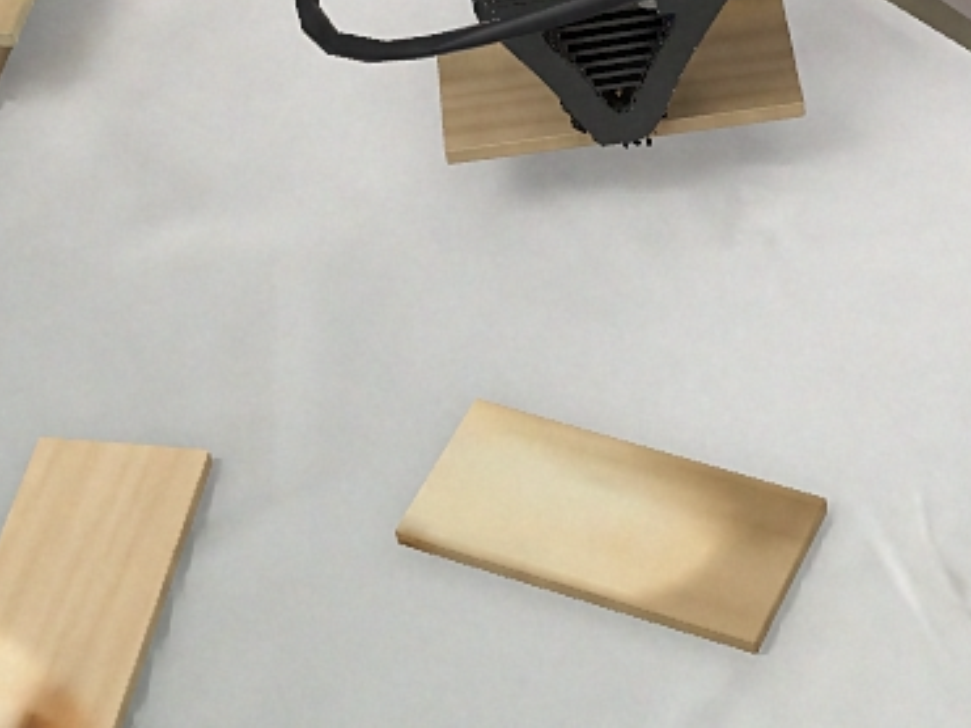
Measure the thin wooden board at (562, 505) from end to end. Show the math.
Physical size ≈ 9.9 cm
Endpoints: (434, 466), (795, 577)
Apparent size = √((795 − 434)² + (577 − 466)²) = 378 px
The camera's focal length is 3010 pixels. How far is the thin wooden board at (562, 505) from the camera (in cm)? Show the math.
Distance = focal length × physical size / apparent size = 3010 × 9.9 / 378 = 78.8 cm
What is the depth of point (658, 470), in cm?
76.2
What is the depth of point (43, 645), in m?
0.741
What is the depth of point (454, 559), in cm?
75.3
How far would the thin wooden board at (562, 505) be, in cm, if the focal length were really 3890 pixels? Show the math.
Distance = focal length × physical size / apparent size = 3890 × 9.9 / 378 = 101.9 cm
